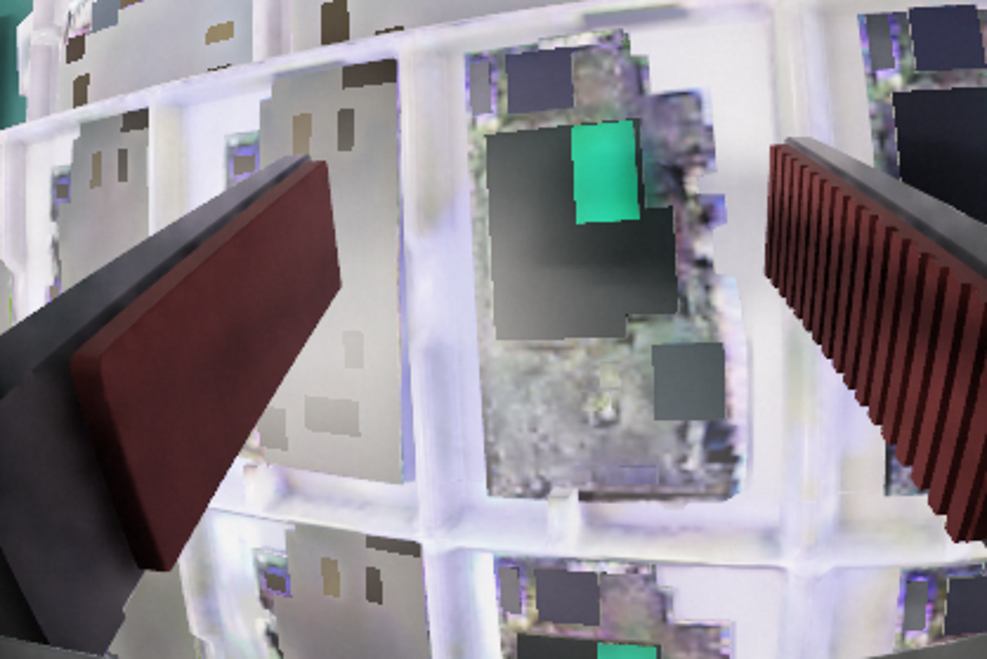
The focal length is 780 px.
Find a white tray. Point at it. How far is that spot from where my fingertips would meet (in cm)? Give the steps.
Where the fingertips would meet: at (550, 205), depth ≈ 12.5 cm
White tray: at (782, 582), depth ≈ 14.0 cm
Ahead = object depth - fingertip depth = 14.0 - 12.5 = 1.5 cm
Right of the fingertips ≈ 4.6 cm
Down from the fingertips ≈ 7.3 cm
Total distance = √(ahead² + right² + down²) = √(1.5² + 4.6² + 7.3²) = 8.8 cm
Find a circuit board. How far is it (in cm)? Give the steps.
Position in the image: (617, 364)
Opposite edges: (594, 30), (620, 502)
Size in pixels = √((620 - 594)² + (502 - 30)²) = 473 px
True size ≈ 9.5 cm
Depth = focal length × true size / size in pixels = 780 × 9.5 / 473 = 15.7 cm
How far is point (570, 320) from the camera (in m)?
0.153
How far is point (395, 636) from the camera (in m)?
0.167
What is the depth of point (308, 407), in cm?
17.3
